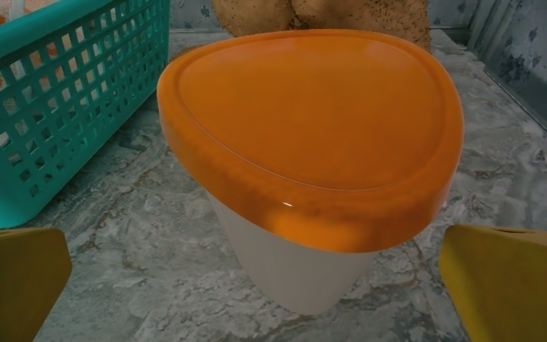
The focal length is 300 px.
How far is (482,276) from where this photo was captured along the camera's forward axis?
6.2 cm

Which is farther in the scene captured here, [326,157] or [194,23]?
[194,23]

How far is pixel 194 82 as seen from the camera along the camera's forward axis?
3.67 inches

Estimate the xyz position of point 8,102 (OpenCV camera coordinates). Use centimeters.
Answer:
(-15.6, -4.0, 17.6)

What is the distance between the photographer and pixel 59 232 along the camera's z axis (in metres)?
0.072

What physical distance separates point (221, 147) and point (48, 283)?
0.167 feet

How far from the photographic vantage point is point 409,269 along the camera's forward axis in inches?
6.20

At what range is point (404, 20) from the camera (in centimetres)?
13.9

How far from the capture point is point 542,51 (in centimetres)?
33.2

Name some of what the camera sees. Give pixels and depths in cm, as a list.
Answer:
- teal plastic basket (24, 35): 12.0 cm

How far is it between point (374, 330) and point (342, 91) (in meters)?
0.112

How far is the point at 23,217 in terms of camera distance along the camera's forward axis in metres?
0.172

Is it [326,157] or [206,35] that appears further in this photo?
[206,35]

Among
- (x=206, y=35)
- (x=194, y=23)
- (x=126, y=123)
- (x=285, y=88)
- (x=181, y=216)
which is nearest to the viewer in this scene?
(x=285, y=88)

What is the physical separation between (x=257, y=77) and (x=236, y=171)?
39 millimetres

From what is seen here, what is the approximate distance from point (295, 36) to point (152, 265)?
135 mm

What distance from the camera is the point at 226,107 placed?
3.24 inches

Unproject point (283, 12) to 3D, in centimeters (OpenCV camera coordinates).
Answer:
(0.6, -8.5, 15.9)
